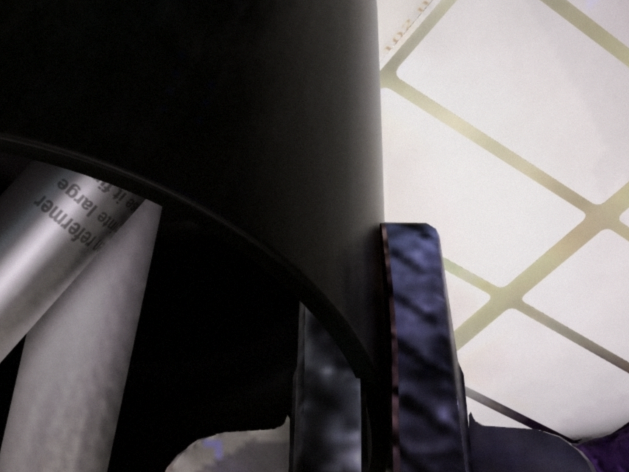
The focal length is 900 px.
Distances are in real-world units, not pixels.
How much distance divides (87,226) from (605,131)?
236 millimetres

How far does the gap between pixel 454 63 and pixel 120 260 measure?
191mm

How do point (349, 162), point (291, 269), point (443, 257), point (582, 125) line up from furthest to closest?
point (443, 257), point (582, 125), point (349, 162), point (291, 269)

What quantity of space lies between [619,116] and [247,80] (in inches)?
9.29

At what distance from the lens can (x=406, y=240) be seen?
4.03 inches

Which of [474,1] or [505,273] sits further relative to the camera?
[505,273]

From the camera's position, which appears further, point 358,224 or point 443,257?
point 443,257

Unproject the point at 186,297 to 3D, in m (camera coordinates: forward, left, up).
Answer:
(0.162, 0.023, -0.011)

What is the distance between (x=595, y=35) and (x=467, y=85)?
4.2 cm

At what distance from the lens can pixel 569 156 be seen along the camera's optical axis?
0.309 m

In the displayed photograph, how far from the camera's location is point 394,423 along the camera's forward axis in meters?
0.083

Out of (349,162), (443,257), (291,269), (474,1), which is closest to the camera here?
(291,269)

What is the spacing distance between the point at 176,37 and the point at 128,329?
0.045 m

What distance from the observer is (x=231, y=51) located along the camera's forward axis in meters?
0.092

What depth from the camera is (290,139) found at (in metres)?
0.090

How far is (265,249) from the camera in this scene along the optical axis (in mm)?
77

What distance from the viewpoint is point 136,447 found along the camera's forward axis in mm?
142

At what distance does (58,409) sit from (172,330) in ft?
0.147

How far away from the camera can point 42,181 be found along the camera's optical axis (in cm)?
10.4

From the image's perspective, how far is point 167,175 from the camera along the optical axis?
0.074m

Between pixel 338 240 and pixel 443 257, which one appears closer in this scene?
pixel 338 240

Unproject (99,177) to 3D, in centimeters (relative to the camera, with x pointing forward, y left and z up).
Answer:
(7.3, 1.7, 0.5)

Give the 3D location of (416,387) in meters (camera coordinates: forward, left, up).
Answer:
(0.086, -0.010, -0.015)
